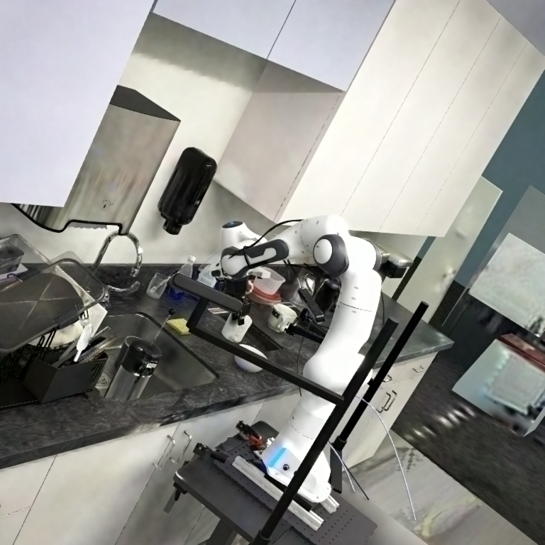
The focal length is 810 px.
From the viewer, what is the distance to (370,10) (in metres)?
2.408

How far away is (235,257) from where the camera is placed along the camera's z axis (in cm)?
244.7

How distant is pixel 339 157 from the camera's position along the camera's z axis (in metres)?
2.787

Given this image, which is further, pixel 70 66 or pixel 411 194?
pixel 411 194

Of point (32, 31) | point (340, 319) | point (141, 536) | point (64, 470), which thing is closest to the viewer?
point (32, 31)

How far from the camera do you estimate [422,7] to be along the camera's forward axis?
2642mm

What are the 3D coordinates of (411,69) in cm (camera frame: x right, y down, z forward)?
(48.4, -70.7, 282.9)

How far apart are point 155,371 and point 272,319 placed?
1.998 ft

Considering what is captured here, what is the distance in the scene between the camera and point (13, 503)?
1883 millimetres

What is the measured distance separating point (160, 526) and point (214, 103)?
138.8cm

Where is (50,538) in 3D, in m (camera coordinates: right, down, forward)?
(-0.580, 0.695, 2.115)

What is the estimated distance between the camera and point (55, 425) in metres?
1.923

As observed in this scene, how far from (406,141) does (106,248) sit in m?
1.299

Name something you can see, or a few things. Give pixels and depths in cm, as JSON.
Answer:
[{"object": "black french press", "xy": [133, 377], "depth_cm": 230.4}, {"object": "glass", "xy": [157, 289], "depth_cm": 286.2}]

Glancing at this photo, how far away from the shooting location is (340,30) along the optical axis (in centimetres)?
235.1

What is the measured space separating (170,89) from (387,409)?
83.50 inches

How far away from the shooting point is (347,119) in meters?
2.679

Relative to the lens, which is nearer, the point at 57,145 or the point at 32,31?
the point at 32,31
